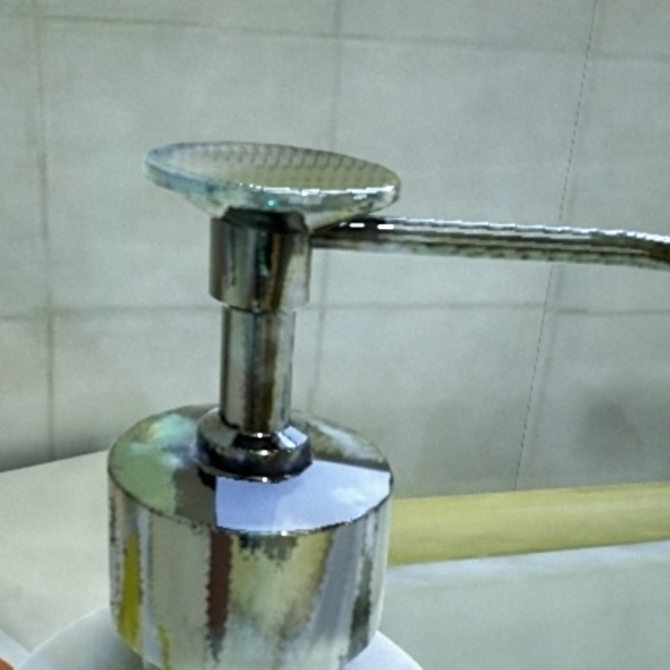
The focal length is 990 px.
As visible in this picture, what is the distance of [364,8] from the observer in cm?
37.9

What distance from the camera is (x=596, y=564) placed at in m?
0.46

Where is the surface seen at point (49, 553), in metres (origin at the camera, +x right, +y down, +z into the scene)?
(-0.108, 0.083, 0.371)

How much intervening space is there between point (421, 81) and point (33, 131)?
0.490 ft

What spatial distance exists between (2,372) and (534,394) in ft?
0.77

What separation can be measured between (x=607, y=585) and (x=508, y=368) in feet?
0.38

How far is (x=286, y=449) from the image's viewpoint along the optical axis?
10.7 cm

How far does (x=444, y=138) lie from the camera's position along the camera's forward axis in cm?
40.5

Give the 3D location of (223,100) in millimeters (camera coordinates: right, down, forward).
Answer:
(-42, -88, 377)

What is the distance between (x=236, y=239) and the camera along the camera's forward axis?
0.324 feet

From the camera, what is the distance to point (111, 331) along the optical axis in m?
0.40

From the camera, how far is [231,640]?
0.332 feet

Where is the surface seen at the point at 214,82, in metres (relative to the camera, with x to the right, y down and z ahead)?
(-0.045, -0.094, 0.374)

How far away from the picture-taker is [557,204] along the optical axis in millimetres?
429

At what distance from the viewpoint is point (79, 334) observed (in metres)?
0.39
